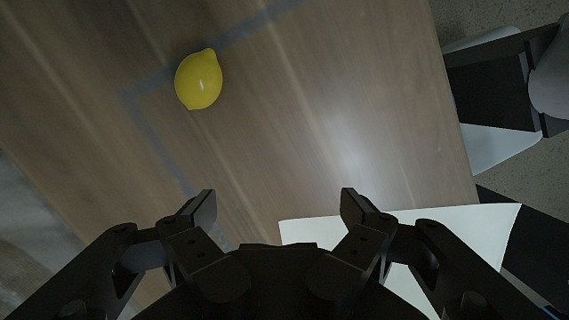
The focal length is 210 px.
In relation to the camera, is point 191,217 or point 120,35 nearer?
point 191,217

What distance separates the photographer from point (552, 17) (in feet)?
3.511

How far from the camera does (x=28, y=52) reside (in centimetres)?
32.5

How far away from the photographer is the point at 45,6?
0.309 m

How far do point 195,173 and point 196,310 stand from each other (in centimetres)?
35.2

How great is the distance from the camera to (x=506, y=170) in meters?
1.290

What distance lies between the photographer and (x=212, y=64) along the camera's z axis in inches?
11.38

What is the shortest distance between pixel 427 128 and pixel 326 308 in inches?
15.68

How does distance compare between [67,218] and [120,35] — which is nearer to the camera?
[120,35]

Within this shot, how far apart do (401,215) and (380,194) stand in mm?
62

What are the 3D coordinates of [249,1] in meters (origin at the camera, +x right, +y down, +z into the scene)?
(-0.051, -0.232, 0.309)

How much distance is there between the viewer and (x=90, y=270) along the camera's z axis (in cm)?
6.9

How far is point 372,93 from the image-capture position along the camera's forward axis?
34.5 cm

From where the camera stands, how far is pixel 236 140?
364mm

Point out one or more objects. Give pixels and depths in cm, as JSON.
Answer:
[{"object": "yellow lemon", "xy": [203, 75], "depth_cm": 28.1}]

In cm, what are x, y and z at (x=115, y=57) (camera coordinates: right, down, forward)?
(-26.2, -15.9, 32.8)

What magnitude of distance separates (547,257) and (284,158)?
679 mm
